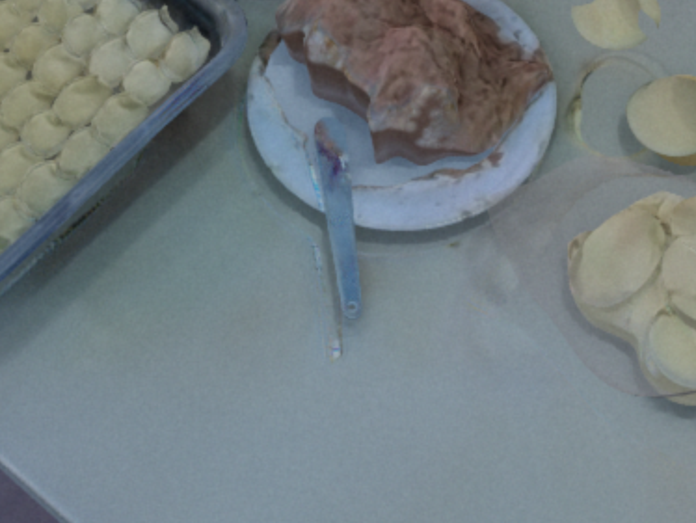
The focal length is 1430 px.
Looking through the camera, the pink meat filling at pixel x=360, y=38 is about one hundred two centimetres away.
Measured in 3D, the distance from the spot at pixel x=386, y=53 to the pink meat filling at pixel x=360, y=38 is three centimetres.
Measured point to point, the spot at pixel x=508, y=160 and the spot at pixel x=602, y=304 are fourteen centimetres apart.
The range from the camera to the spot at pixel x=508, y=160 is one hundred three centimetres.
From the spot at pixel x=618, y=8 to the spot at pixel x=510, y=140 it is sixteen centimetres.
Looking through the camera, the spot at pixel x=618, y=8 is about one hundred eleven centimetres away.
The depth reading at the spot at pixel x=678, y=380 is ninety-two centimetres.
